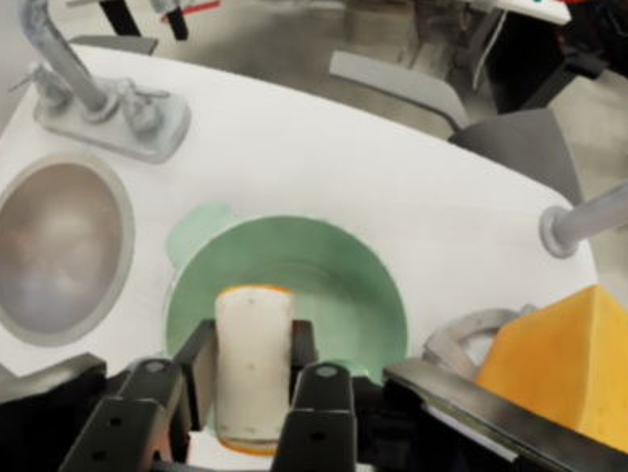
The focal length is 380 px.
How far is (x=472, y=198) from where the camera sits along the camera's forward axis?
275 mm

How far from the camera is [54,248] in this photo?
306 mm

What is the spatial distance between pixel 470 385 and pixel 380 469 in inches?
1.18

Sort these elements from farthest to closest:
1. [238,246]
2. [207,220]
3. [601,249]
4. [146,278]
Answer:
1. [601,249]
2. [146,278]
3. [238,246]
4. [207,220]

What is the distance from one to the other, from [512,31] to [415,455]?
1.290 m

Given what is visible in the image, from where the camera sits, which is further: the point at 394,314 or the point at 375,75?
the point at 375,75

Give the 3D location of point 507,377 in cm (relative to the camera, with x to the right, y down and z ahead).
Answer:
(10.9, 7.8, 18.5)

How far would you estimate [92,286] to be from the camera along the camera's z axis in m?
0.300

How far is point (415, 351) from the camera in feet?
0.811

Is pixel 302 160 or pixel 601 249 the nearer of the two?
pixel 302 160

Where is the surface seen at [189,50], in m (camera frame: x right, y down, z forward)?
(-0.478, -0.728, 1.325)

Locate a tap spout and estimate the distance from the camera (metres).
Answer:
(73, 67), 0.207 metres

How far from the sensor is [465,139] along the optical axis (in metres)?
0.544

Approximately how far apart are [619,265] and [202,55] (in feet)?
6.104

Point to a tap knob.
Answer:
(136, 113)

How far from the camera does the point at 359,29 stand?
1.379 meters

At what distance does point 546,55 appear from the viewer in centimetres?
94.0

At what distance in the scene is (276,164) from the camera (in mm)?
275

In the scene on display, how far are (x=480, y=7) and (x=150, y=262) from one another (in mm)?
847
